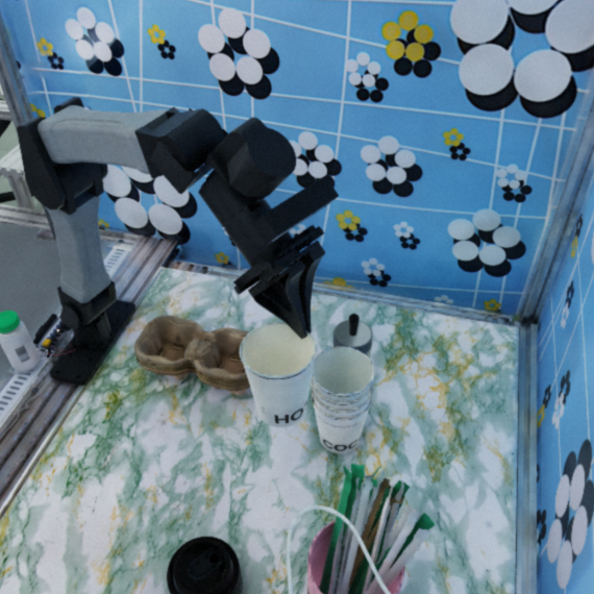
[request] What's the depth to the spot at 487,351?
[reply] The spot at 487,351 sits about 110.2 centimeters away.
[request] Can you tell if the white paper cup located at 277,357 is more than 50 centimeters away from the camera? (yes/no)
[reply] Yes
[request] The cup carrier located at 223,348 or the white wrapped straw located at 364,504, farther from camera?
[reply] Looks like the cup carrier.
[request] Compared with the spot at 370,293, is the spot at 318,470 closer to the camera? (yes/no)
[reply] Yes
[request] what depth is the black cup lid located at 190,579 at
[reply] It's 75.5 centimeters away.
[request] Which has the larger depth value, the spot at 70,324 or the spot at 78,169?
[reply] Farther: the spot at 70,324
[request] Range to the spot at 321,586?
[reply] About 74.0 centimeters from the camera.
